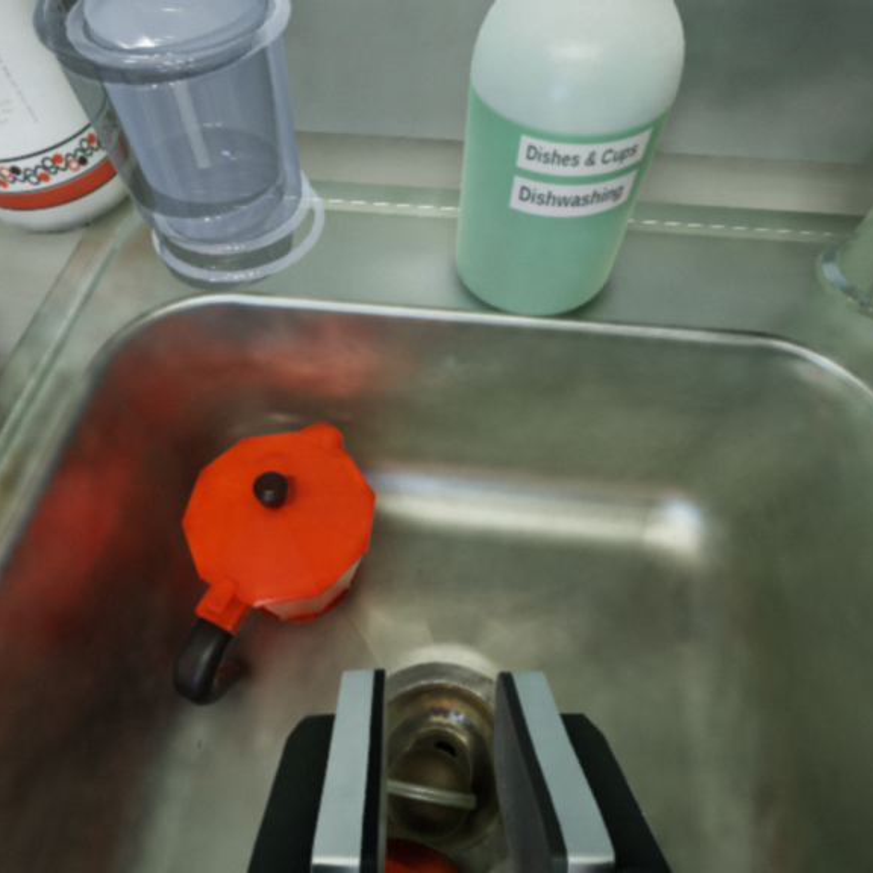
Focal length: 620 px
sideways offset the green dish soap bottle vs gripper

right 2.2 inches

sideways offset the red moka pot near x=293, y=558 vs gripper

left 2.6 inches

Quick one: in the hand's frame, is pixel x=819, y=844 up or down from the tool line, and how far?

down 7.2 inches

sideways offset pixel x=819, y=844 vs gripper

right 7.5 inches

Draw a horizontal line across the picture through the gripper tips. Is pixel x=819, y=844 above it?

no

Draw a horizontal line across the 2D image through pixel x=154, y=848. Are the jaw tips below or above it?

above

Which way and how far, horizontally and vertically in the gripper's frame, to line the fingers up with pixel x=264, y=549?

left 3.2 inches / down 2.1 inches

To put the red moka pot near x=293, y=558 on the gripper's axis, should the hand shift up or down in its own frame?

down

